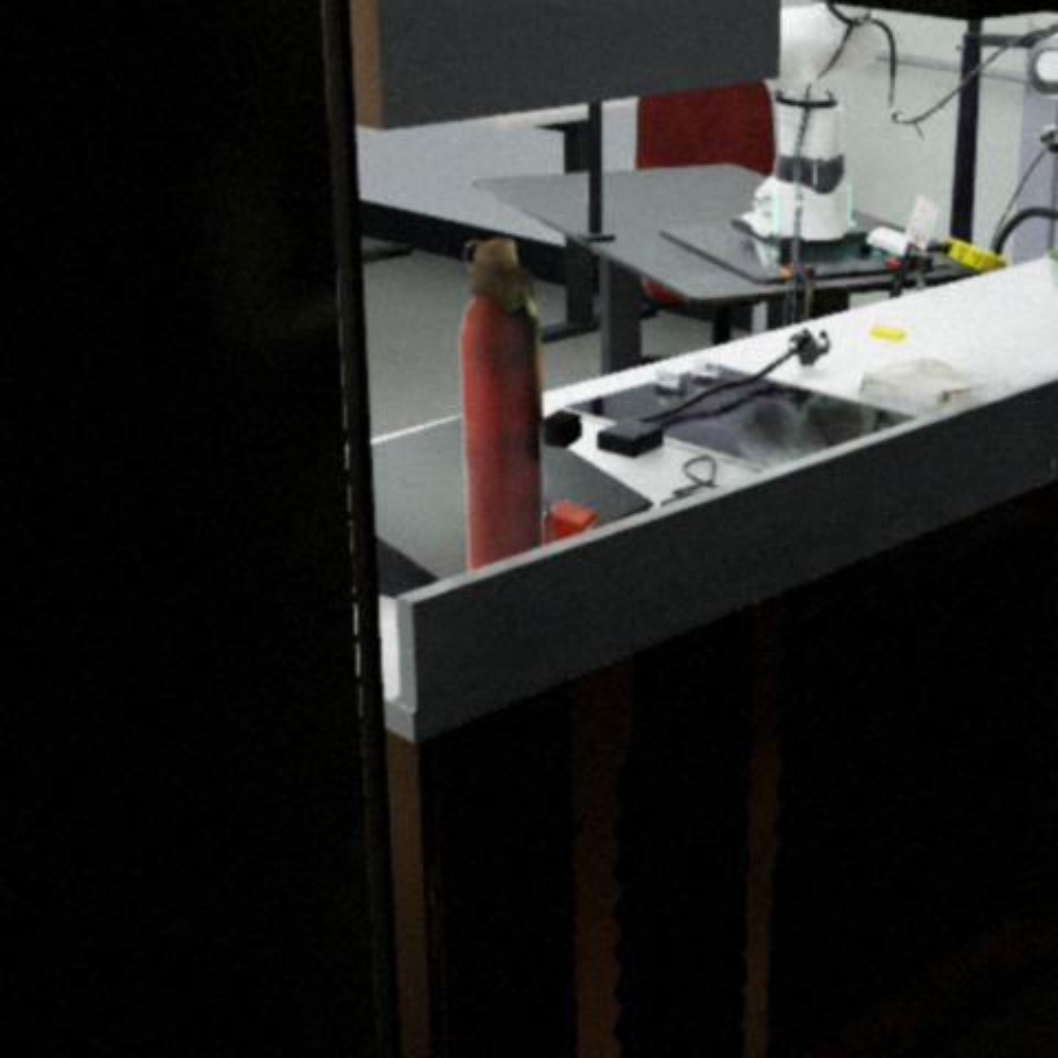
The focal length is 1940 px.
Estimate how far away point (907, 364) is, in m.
2.652
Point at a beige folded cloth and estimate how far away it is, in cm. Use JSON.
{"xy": [898, 384], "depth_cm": 256.1}
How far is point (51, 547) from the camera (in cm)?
138.4
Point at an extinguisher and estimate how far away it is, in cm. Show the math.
Position in the image: (510, 499)
Edges: (460, 405), (544, 402)
Apparent size = sqrt((544 - 460)^2 + (405 - 402)^2) = 84 px
Actual size ≈ 7.7 cm
Distance = focal length * actual size / apparent size = 1940 * 7.7 / 84 = 177.8 cm
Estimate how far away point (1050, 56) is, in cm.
292.0
